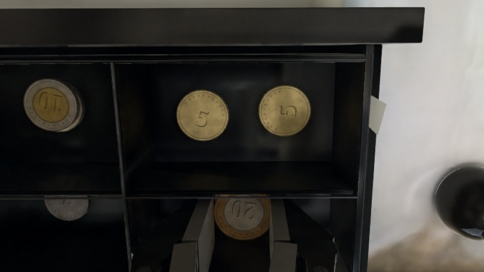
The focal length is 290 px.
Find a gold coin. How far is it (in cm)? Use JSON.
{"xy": [288, 101], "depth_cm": 14.8}
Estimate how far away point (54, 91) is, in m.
0.145
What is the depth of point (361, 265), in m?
0.137
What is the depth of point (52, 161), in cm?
15.6
